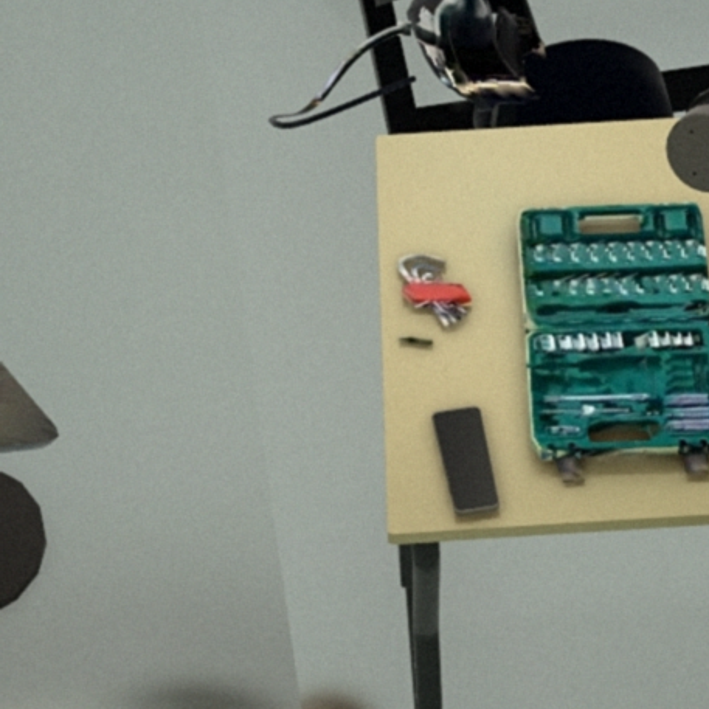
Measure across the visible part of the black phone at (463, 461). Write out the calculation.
Actual size ~ 6.1 cm
Endpoints: (443, 466), (490, 456)
Size in pixels = sqrt((490 - 443)**2 + (466 - 456)**2) = 48 px
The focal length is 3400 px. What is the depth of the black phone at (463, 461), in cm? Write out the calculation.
Depth = focal length * actual size / size in pixels = 3400 * 6.1 / 48 = 432.1 cm
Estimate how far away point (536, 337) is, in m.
4.46
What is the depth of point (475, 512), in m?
4.32
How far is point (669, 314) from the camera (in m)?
4.48
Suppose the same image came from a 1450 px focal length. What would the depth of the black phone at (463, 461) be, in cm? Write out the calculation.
Depth = focal length * actual size / size in pixels = 1450 * 6.1 / 48 = 184.3 cm
